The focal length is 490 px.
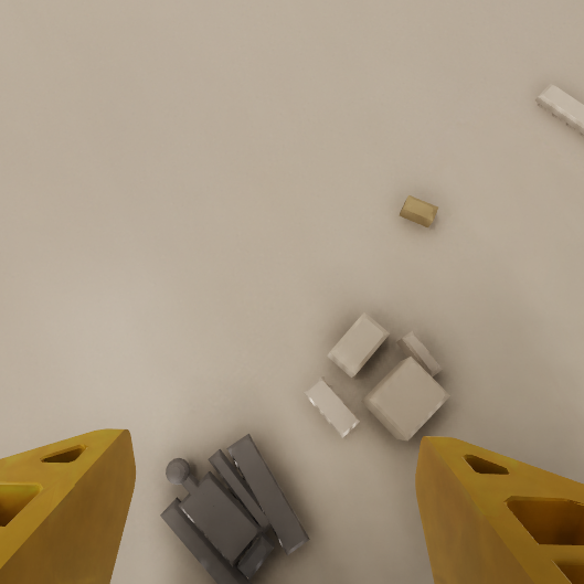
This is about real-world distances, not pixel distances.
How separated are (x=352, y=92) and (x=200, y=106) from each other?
61 mm

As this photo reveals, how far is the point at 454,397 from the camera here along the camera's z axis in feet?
0.536

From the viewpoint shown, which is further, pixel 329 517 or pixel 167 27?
pixel 167 27

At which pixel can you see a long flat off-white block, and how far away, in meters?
[571,115], 0.184 meters

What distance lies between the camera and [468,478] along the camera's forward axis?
7.6 cm

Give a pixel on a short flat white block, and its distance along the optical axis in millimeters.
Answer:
(321, 388), 160 millimeters

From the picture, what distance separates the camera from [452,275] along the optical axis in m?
0.173

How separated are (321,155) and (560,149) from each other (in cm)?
8.9

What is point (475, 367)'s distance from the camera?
16.6 cm

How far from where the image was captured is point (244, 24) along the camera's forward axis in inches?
7.83

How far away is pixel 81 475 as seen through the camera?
2.93 inches

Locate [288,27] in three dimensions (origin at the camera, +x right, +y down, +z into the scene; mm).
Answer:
(-1, -111, 199)

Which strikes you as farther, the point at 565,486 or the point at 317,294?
the point at 317,294

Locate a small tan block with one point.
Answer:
(423,215)

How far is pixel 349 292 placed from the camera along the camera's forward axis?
0.563 feet

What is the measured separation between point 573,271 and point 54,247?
0.183 meters

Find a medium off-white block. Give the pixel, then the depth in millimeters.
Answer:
[363, 333], 157 millimeters

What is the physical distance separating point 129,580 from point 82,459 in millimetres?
93

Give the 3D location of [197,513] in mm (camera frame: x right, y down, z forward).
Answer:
(-28, 64, 150)

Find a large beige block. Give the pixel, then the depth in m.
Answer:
(405,399), 0.146 m

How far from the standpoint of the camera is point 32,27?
0.198 metres

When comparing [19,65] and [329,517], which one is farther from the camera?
[19,65]

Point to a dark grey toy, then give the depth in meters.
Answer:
(236, 526), 0.149 meters
